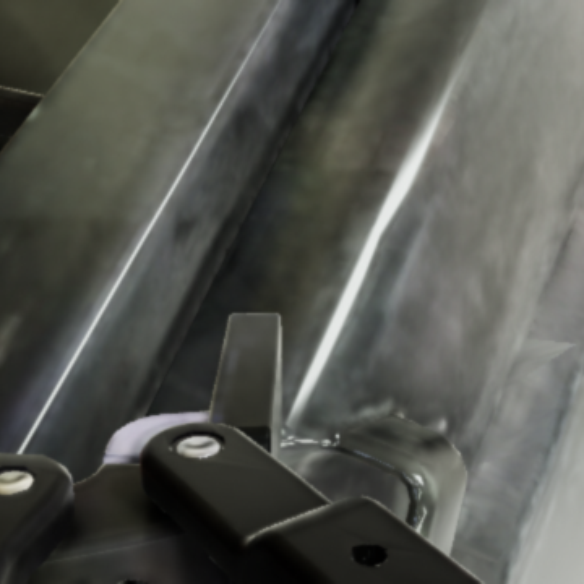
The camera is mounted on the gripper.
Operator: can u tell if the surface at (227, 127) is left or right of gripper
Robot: left
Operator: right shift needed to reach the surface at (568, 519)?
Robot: yes
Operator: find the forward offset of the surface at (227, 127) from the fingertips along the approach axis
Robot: about 4.6 centimeters
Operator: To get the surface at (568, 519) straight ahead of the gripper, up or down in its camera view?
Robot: down
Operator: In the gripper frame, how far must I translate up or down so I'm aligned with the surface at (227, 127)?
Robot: 2.5 centimeters up
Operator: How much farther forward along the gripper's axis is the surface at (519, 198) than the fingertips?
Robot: about 8.6 centimeters
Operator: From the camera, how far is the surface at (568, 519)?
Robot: about 29.4 centimeters
